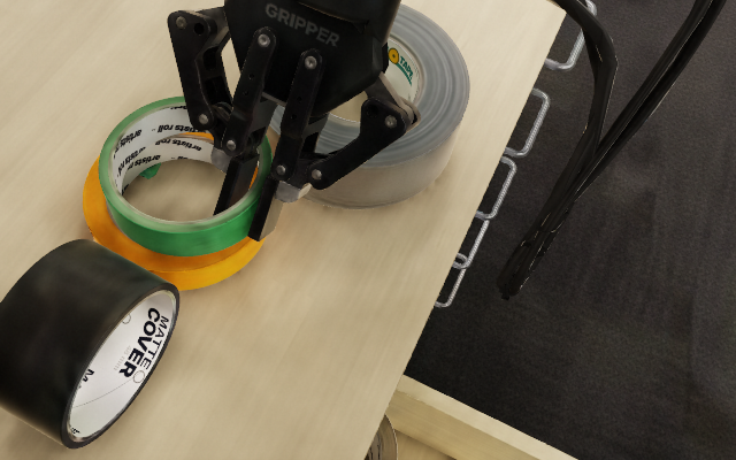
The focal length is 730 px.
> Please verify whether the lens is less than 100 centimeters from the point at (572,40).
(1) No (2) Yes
(1) No
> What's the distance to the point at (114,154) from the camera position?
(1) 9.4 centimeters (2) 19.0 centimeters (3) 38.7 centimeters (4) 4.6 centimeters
(3) 38.7 centimeters
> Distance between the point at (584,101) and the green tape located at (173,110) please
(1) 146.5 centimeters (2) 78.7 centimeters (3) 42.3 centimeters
(1) 146.5 centimeters
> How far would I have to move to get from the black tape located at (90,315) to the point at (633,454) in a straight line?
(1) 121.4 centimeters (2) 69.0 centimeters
(1) 121.4 centimeters
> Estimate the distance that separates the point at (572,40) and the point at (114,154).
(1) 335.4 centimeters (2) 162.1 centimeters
(2) 162.1 centimeters
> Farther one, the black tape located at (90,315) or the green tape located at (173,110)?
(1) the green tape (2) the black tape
(1) the green tape
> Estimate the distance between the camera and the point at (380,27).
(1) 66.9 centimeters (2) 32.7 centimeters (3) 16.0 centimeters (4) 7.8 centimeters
(2) 32.7 centimeters
